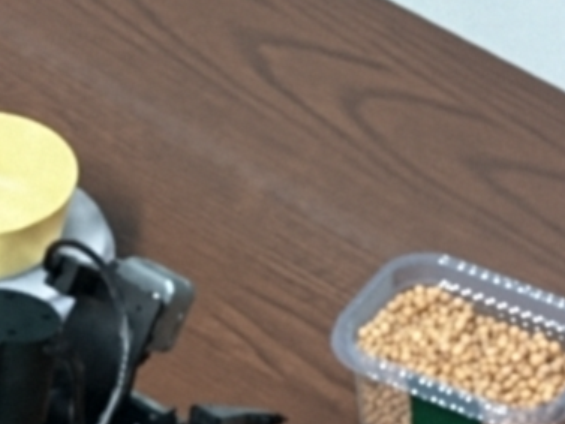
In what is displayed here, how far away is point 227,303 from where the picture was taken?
287.7 cm

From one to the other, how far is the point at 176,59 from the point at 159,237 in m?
0.189

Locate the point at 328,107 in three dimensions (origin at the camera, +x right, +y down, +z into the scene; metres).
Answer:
(0.030, -0.069, 3.037)

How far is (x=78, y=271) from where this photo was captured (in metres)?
2.470

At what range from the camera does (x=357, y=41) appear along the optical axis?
3095 mm

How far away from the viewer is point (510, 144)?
301.0cm

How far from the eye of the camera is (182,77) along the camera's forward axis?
120.47 inches

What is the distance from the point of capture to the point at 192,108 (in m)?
3.033

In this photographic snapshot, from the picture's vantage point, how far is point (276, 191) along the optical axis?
2.967 m

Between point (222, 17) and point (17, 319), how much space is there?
736mm

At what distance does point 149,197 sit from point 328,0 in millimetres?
246

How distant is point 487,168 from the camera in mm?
2989

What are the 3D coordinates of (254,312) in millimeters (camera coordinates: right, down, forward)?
(-18, 62, 2871)

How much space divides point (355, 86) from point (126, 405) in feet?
2.015

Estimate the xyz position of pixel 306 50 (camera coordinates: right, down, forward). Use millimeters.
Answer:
(16, -108, 3086)

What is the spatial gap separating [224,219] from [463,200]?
155 mm

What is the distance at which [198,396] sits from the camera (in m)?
2.808
